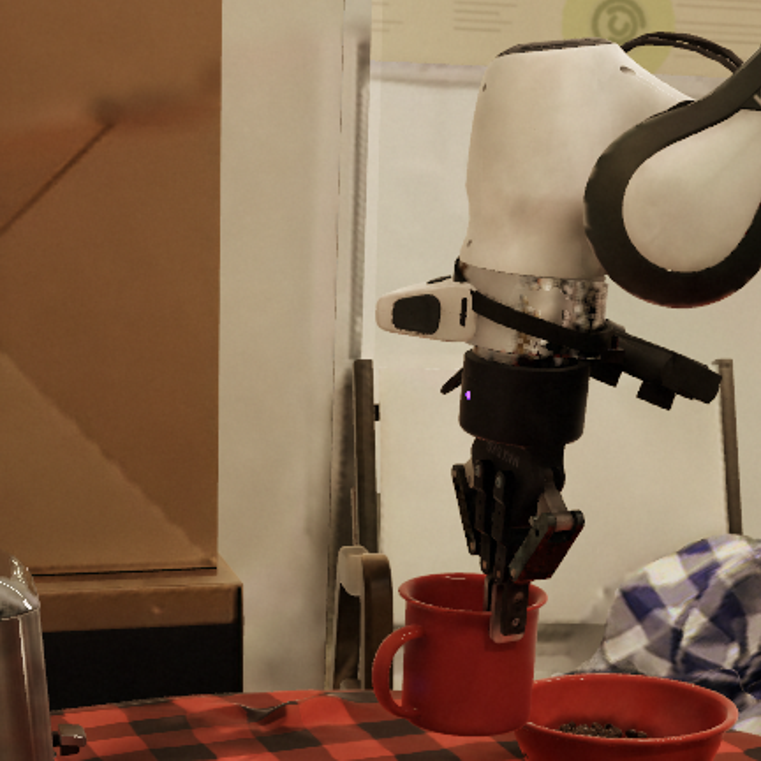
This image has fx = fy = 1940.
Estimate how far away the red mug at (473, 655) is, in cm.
121.7
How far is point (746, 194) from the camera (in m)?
0.983
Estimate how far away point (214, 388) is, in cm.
185.3
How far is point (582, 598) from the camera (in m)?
2.223
